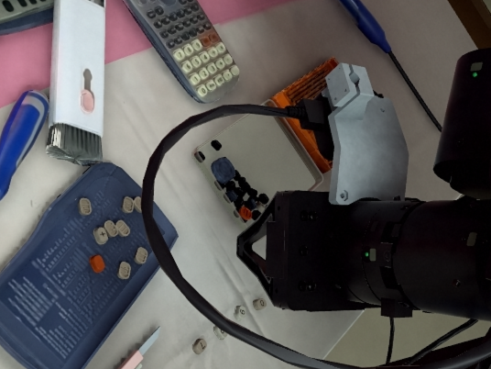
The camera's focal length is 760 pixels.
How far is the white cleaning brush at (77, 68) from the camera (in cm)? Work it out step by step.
Real size ≈ 3.9 cm
Endpoints: (50, 68), (104, 69)
Size in pixels = √((104 − 50)² + (69 − 68)²) = 54 px
Distance from the camera = focal length × real size / size in pixels = 760 × 3.9 / 54 = 54.9 cm
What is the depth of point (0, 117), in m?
0.500
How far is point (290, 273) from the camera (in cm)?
40.9
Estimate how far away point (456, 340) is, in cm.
174.6
